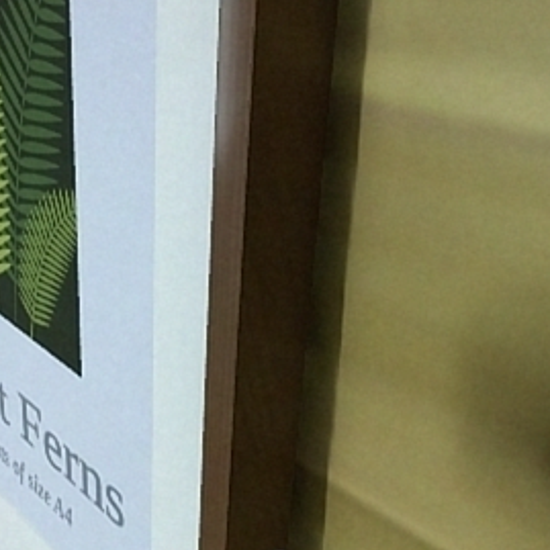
* **the surface at (187, 13) z-depth (cm):** 19.5
* **the surface at (76, 295) z-depth (cm):** 25.6
* **the surface at (285, 530) z-depth (cm):** 21.7
* **the surface at (3, 279) z-depth (cm):** 28.5
* **the surface at (317, 182) z-depth (cm):** 18.2
* **the surface at (86, 279) z-depth (cm):** 25.0
